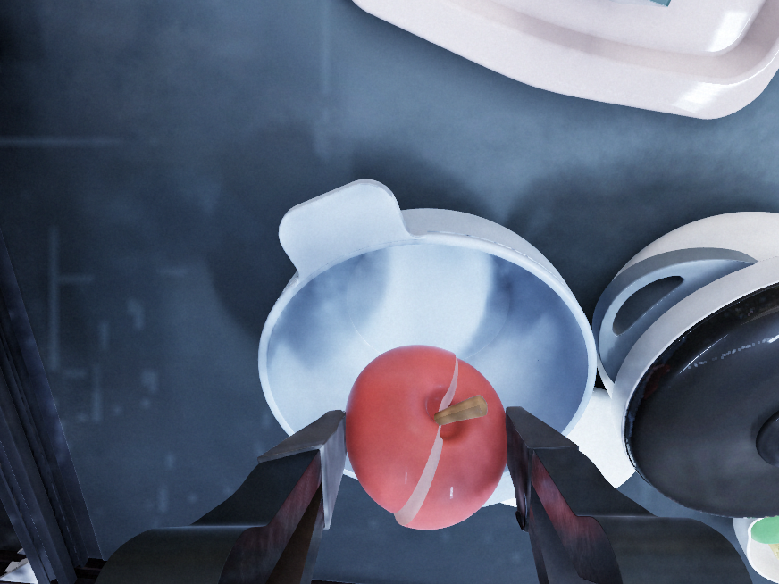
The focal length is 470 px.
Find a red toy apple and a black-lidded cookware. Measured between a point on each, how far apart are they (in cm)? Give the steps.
Red toy apple: pixel (452, 446), depth ≈ 12.7 cm
Black-lidded cookware: pixel (769, 374), depth ≈ 14.2 cm
Gap across the image ≈ 9.8 cm
Depth gap = 14.2 − 12.7 = 1.5 cm
Straight-line distance = √(gap across the image² + depth gap²) = √(9.8² + 1.5²) = 9.9 cm
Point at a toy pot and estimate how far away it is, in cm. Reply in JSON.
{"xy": [664, 296], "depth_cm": 15.4}
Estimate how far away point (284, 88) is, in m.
0.168
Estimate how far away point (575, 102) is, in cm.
17.0
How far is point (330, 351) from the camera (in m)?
0.208
